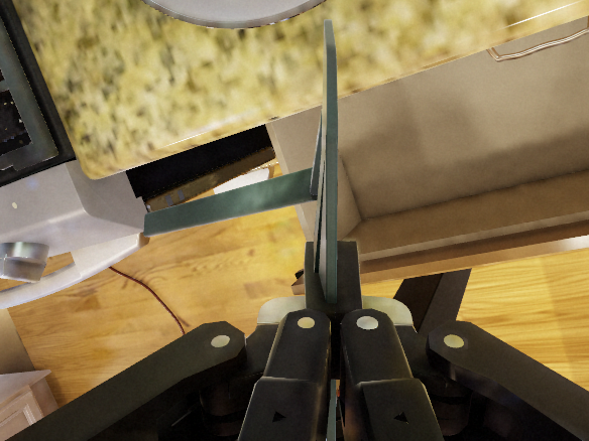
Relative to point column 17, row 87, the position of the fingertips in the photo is lower.
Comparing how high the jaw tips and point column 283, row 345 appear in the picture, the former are higher.
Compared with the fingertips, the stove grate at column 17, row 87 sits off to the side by 262 mm to the left.
